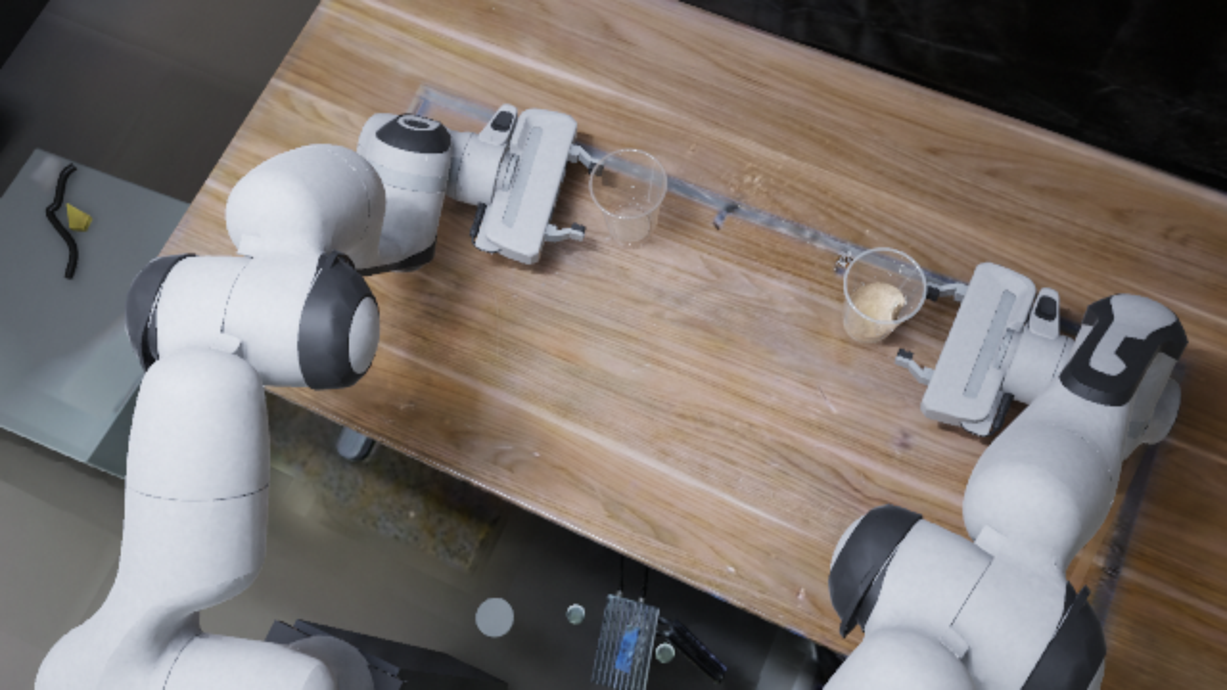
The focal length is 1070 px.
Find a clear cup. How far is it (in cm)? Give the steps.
Position in the image: (896, 261)
Endpoints: (884, 247), (884, 339)
Apparent size = 339 - 247 = 92 px
Real size: about 11.0 cm
Depth = focal length * real size / apparent size = 1070 * 11.0 / 92 = 127.9 cm
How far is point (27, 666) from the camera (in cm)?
213.6
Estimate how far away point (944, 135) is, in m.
1.432
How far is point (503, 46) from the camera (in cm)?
151.3
